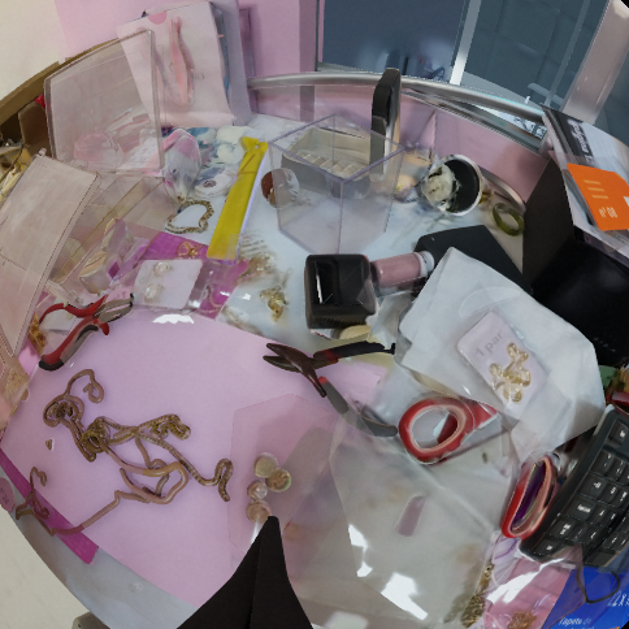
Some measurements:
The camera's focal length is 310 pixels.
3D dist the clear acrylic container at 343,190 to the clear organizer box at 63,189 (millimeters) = 280
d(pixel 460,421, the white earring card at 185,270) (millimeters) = 250
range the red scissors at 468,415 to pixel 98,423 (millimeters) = 284
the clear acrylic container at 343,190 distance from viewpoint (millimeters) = 184
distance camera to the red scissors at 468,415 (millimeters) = 192
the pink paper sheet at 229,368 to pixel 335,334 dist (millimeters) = 85
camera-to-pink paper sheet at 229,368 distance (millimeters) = 223
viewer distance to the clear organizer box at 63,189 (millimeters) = 217
